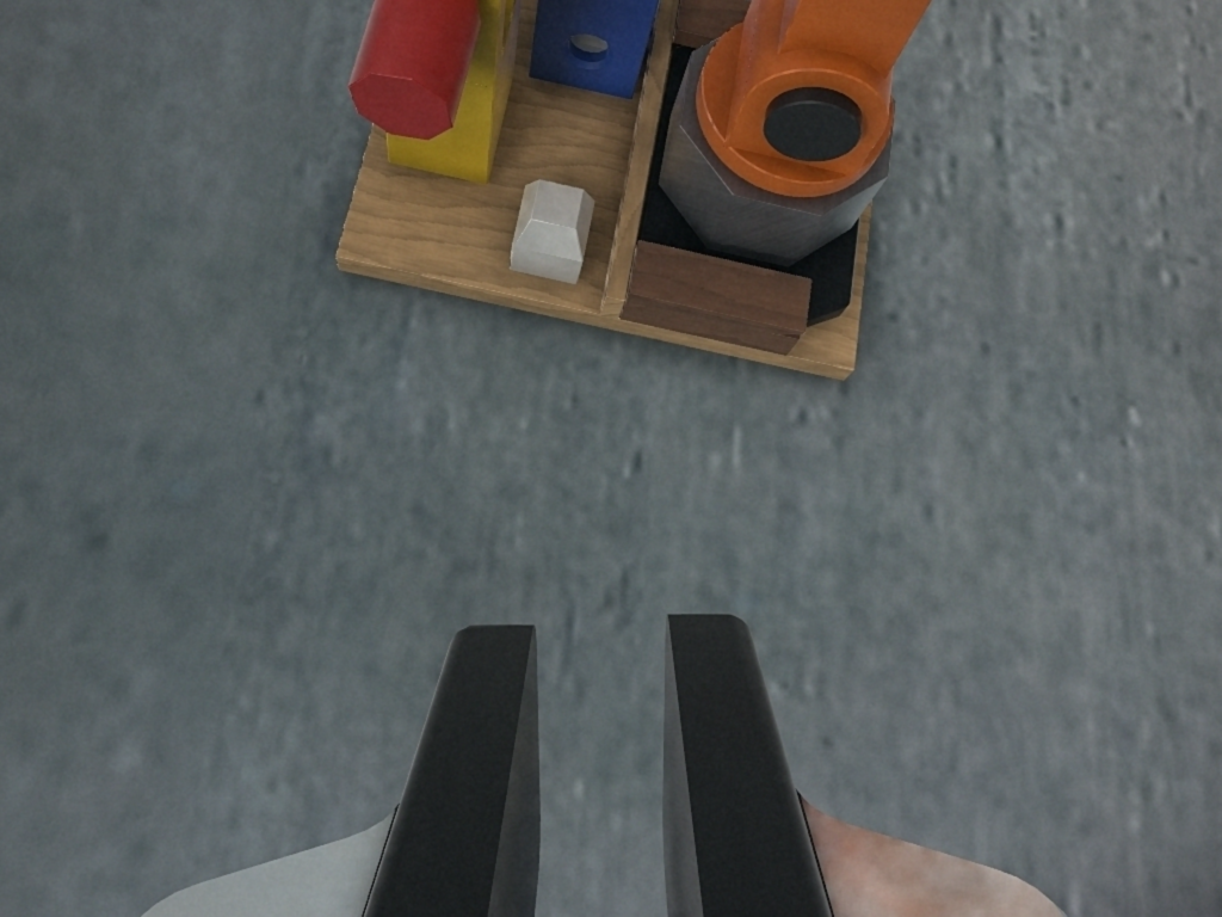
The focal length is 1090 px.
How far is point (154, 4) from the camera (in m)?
0.23
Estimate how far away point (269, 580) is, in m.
0.19
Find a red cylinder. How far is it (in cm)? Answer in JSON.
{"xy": [420, 96], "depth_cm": 15.8}
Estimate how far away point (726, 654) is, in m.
0.07
